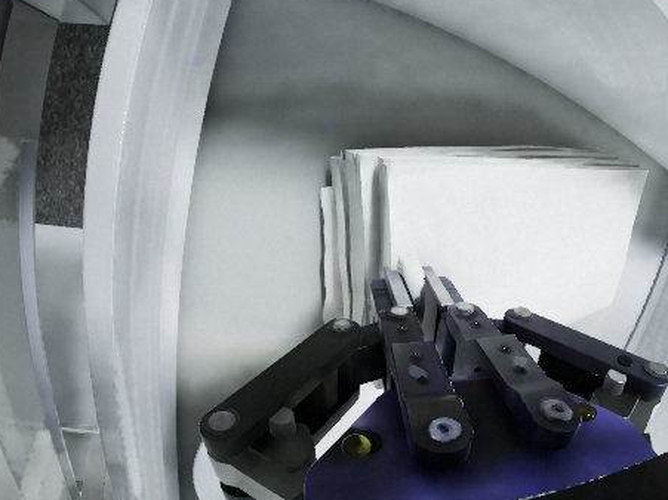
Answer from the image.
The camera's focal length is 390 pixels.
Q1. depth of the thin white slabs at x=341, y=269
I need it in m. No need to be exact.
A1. 0.20 metres

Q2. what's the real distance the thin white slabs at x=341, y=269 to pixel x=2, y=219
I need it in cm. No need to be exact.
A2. 17 centimetres

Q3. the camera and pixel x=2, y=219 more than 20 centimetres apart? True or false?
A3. false

